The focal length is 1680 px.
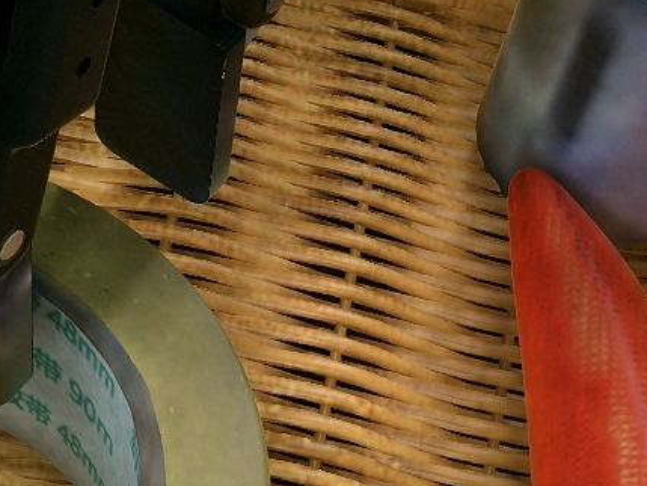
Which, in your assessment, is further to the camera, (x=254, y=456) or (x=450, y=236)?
(x=450, y=236)

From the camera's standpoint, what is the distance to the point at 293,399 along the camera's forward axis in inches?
12.04

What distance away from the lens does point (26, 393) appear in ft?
0.88

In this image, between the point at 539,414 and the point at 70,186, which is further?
the point at 70,186

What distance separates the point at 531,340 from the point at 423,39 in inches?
3.16

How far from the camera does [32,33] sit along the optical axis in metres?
0.17

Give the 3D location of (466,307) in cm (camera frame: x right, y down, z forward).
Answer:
(2.7, 1.2, 31.2)

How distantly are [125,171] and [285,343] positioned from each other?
0.144 feet

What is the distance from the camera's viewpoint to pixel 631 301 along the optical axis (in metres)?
0.29

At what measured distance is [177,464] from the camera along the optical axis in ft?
0.76

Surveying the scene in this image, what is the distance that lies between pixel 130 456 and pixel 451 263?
3.73 inches

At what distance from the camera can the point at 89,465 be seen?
0.876 feet

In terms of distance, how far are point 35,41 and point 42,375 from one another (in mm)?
98

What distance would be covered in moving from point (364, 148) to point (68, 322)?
0.320 feet

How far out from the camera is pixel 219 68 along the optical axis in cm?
23.6

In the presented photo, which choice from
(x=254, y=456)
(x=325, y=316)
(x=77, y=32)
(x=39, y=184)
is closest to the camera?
(x=77, y=32)

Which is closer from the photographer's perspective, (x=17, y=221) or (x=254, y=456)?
(x=17, y=221)

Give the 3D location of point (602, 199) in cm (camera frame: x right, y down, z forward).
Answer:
(5.2, -0.8, 31.1)

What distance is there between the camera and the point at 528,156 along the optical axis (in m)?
0.31

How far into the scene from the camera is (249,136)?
32.3 cm

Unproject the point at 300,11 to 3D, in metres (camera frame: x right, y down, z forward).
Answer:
(-0.005, -0.047, 0.344)

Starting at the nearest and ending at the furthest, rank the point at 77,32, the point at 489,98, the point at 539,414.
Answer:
the point at 77,32 < the point at 539,414 < the point at 489,98

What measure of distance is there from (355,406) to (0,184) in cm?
12.0
